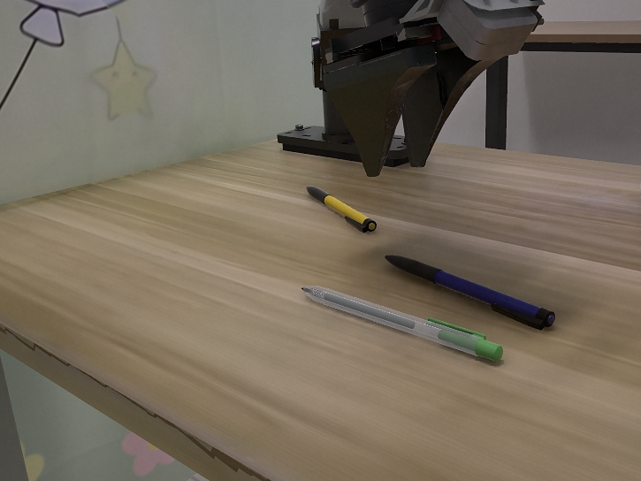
What's farther from the viewpoint: the yellow pen at x=354, y=216 or the blue pen at x=540, y=316?
(1) the yellow pen (2) the blue pen
Answer: 1
checking depth order, pixel x=579, y=428 or the clear pen at x=441, y=335 nearer the camera?
(1) pixel x=579, y=428 (2) the clear pen at x=441, y=335
Answer: 1
Could you tell me how far apart the clear pen at x=441, y=335 and the yellow pen at x=354, y=216 really are?
(1) 8.0 cm (2) 40.2 cm (3) 23.5 cm (4) 13.7 cm
Answer: 3
